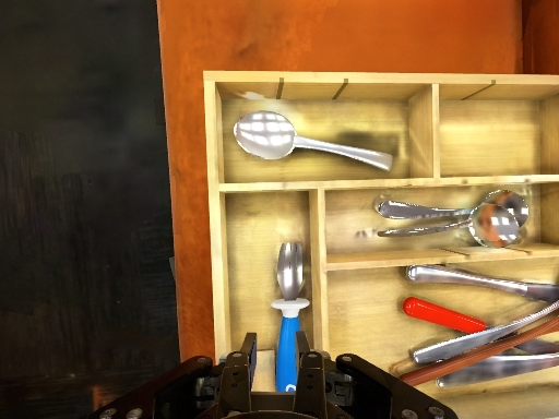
L/R offset from the jaws to the silver spoon at (495, 227) (inches; use signs: + is right): +8.0
L/R offset from the jaws to the red handled utensil at (425, 311) (inches; count right as positive): +5.2
L/R offset from the jaws to the teaspoon at (395, 210) (inches; positive means right): +4.2
